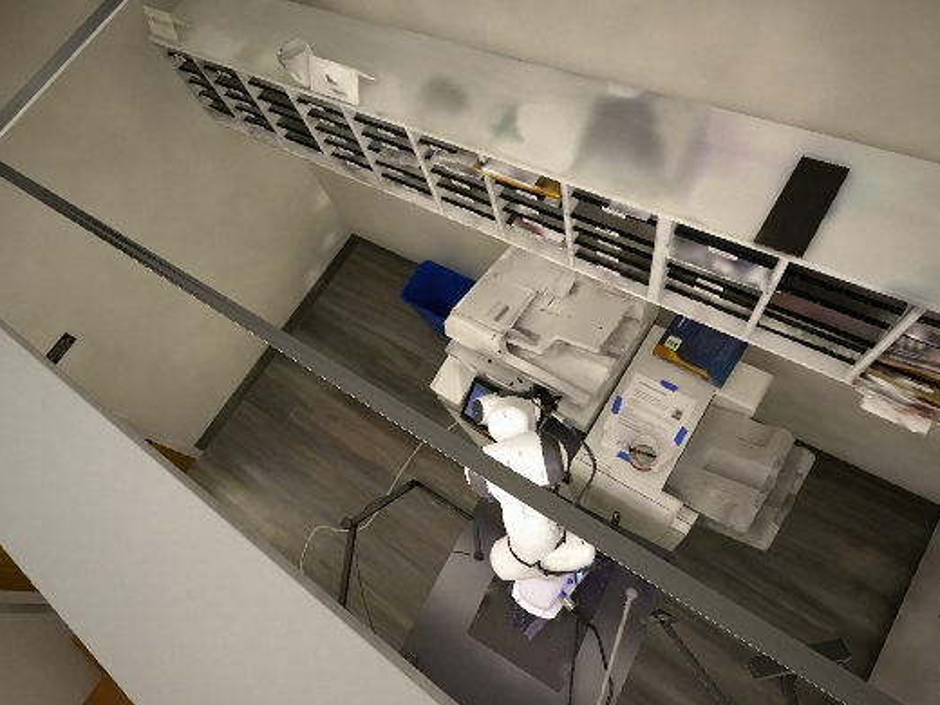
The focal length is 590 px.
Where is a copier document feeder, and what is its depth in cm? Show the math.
Pixel: (584, 335)
Edge pixels: (478, 282), (621, 357)
Size in the image = √((621 − 478)² + (357 − 282)²) = 161 px
True size ≈ 53.8 cm
Depth = focal length × true size / size in the image = 590 × 53.8 / 161 = 197.2 cm
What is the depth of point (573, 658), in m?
1.66
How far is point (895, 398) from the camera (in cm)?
137.8
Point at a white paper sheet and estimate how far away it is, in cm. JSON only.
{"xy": [624, 423], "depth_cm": 194.0}
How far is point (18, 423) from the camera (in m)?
0.84
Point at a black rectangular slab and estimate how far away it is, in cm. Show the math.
Pixel: (816, 178)
Edge pixels: (781, 193), (823, 217)
Size in the image = √((823 − 781)² + (217 − 193)²) = 48 px
True size ≈ 9.5 cm
Depth = focal length × true size / size in the image = 590 × 9.5 / 48 = 116.8 cm
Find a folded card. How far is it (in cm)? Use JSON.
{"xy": [328, 78], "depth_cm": 170.8}
